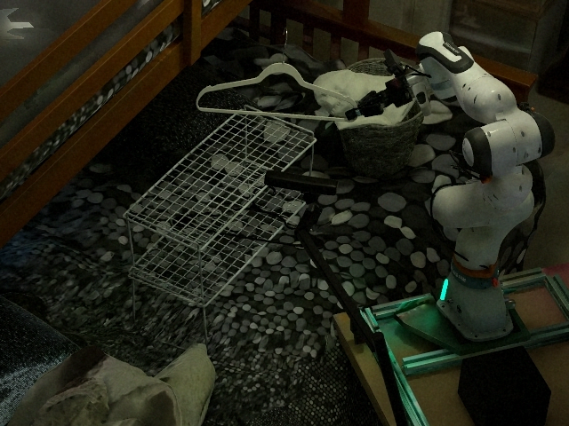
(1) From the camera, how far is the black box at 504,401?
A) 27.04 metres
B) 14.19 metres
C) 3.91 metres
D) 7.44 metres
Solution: C)
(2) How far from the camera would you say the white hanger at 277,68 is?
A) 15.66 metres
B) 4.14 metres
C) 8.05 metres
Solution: B)
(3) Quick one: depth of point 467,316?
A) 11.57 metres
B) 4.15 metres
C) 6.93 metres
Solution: B)
